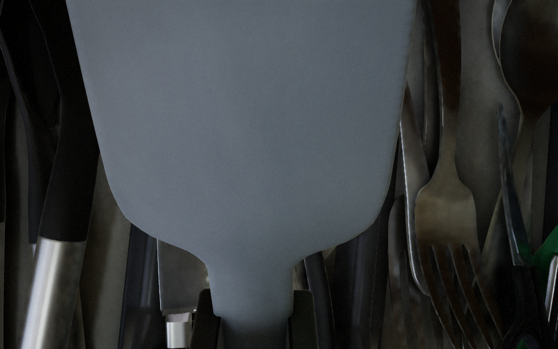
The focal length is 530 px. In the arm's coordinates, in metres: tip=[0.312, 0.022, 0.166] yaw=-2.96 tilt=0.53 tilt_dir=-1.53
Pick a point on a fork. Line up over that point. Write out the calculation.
Fork: pixel (457, 218)
Where the gripper would land: (247, 261)
Gap right in the image ≈ 0.108 m
Gap up in the image ≈ 0.021 m
Image right, in the arm's axes = (cos(yaw), sin(yaw)) = (cos(-2.96), sin(-2.96)) = (-0.984, -0.181)
Image up, in the arm's axes = (-sin(yaw), cos(yaw)) = (0.181, -0.984)
Move = gap right · image right + gap up · image up = 0.108 · (-0.984, -0.181) + 0.021 · (0.181, -0.984) = (-0.102, -0.040) m
Goal = tip + move = (0.312, 0.022) + (-0.102, -0.040) = (0.210, -0.018) m
Length of the move = √((-0.102)² + (-0.040)²) = 0.110 m
Lined up before moving (within 0.02 m)? 0.110 ≥ 0.02, so no
